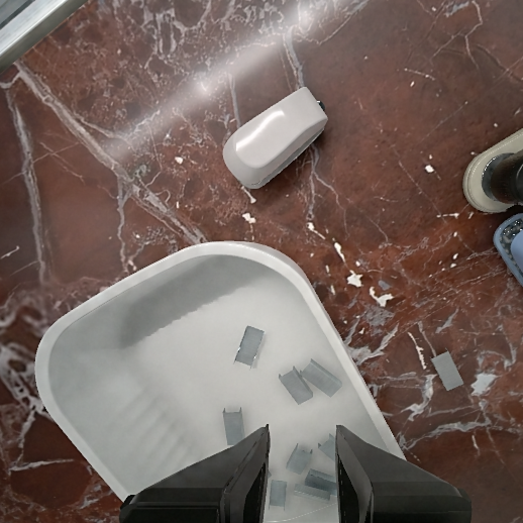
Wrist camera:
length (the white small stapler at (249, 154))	6.0cm
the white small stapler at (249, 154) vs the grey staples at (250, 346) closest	the white small stapler
